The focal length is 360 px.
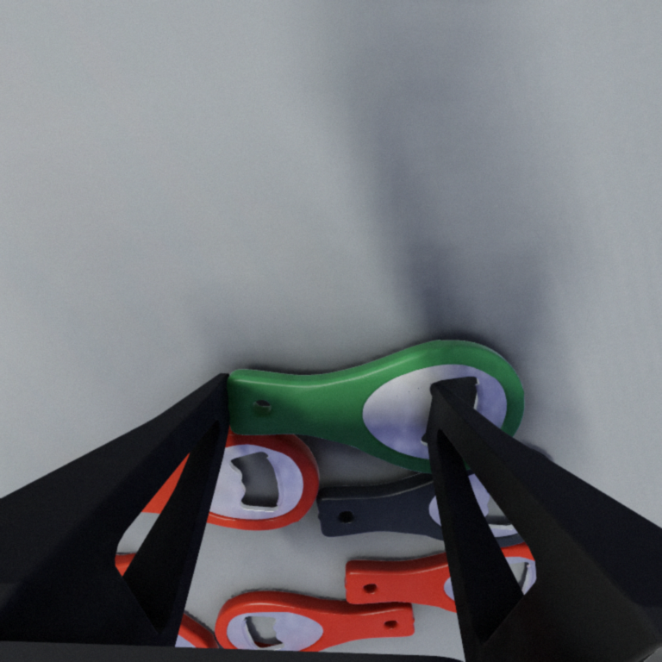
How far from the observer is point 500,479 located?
0.231 feet

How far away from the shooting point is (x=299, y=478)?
132mm

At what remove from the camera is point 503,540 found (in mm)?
144

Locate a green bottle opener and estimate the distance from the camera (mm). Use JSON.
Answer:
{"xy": [308, 404], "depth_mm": 112}

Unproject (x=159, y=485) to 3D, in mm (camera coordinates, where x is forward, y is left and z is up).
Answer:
(71, 34, -31)

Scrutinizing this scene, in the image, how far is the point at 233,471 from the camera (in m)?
0.131

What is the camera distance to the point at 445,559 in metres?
0.152

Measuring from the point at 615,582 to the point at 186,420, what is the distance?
0.079 metres

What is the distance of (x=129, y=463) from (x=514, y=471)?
70mm

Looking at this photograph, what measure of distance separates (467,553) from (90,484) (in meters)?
0.086

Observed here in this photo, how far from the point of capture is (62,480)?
0.058 meters

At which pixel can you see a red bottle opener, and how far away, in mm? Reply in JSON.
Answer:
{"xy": [411, 584], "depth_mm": 155}

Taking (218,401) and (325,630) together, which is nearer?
(218,401)

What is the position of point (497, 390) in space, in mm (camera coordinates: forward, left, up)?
(111, -52, -18)

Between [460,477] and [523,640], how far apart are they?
4.0 centimetres

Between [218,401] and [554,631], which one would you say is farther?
[218,401]

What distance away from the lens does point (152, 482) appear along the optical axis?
68 millimetres

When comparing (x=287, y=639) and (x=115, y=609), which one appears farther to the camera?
(x=287, y=639)

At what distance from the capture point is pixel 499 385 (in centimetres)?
11.0
